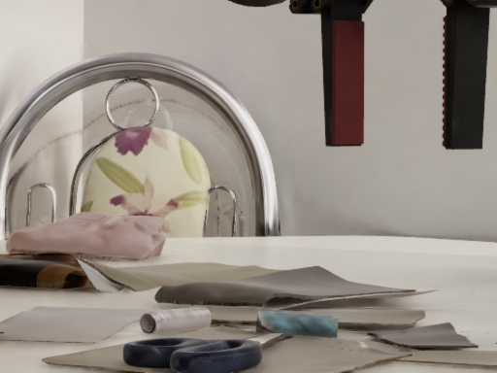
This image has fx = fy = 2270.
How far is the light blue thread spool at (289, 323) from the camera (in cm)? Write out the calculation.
Actual size: about 5.3 cm
Edge pixels: (256, 321), (337, 327)
Size in the image = sqrt((337 - 256)^2 + (327 - 321)^2) = 81 px
Depth = focal length * actual size / size in the image = 2270 * 5.3 / 81 = 148.5 cm
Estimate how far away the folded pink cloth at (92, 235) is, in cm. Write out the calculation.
Actual size: about 14.7 cm
Edge pixels: (11, 233), (164, 237)
Size in the image = sqrt((164 - 11)^2 + (237 - 233)^2) = 153 px
Depth = focal length * actual size / size in the image = 2270 * 14.7 / 153 = 218.1 cm
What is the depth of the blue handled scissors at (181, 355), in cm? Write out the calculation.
Actual size: about 8.0 cm
Edge pixels: (123, 358), (261, 352)
Size in the image = sqrt((261 - 123)^2 + (358 - 352)^2) = 138 px
Depth = focal length * actual size / size in the image = 2270 * 8.0 / 138 = 131.6 cm
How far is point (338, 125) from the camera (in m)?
1.272
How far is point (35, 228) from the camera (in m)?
2.170
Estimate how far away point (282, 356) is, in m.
1.366
